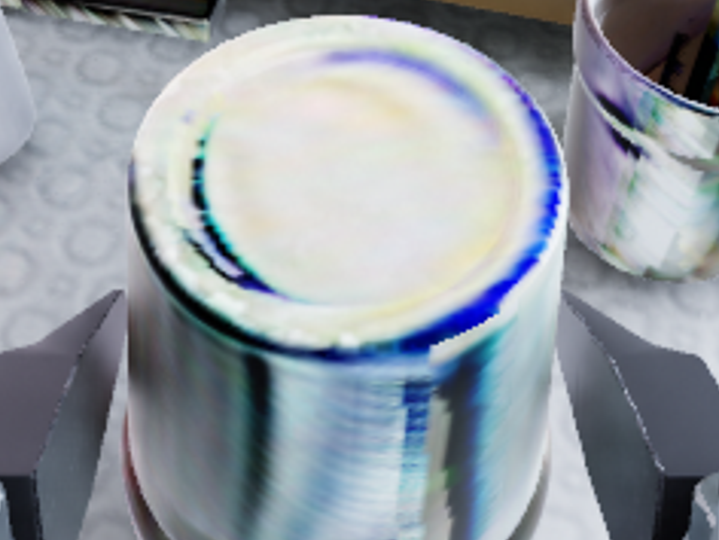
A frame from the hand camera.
### How far do you reckon the cup at (705, 166) is from point (278, 382), in meters?
Estimated: 0.159 meters.

### dist point (324, 263) to point (367, 504), in meters?
Around 0.035 meters, point to point.

### Which one is more distant from the lens: point (604, 151) or point (278, 382)?
point (604, 151)

### how far is point (418, 273) from point (604, 151) in real life
[meters]
Roughly 0.155 meters in a straight line.

### Estimate the camera's range to the cup at (705, 166). [meters]
It's about 0.259 meters away.

### Point (418, 273) closer than 0.11 meters to the lens?
no

